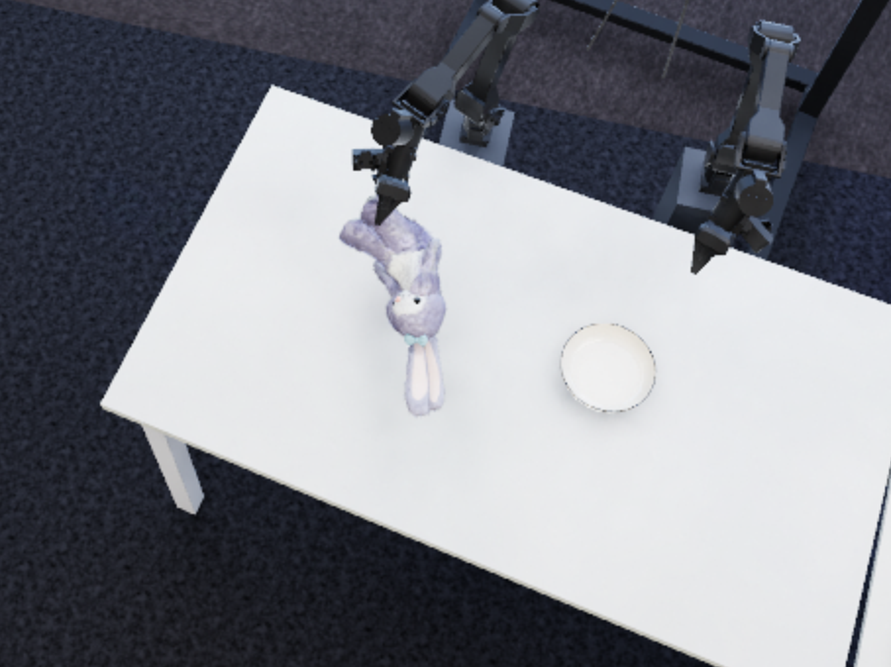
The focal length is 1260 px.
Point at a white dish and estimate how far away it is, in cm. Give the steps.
Pixel: (587, 361)
Edge pixels: (561, 368), (655, 368)
Span in pixels = 655 - 561 = 94 px
True span ≈ 17.5 cm
Depth = focal length × true span / span in pixels = 1260 × 17.5 / 94 = 234.6 cm
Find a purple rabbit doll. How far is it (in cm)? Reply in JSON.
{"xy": [399, 246], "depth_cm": 235.2}
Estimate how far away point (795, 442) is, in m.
2.34
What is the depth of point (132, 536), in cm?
301.1
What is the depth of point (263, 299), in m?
2.48
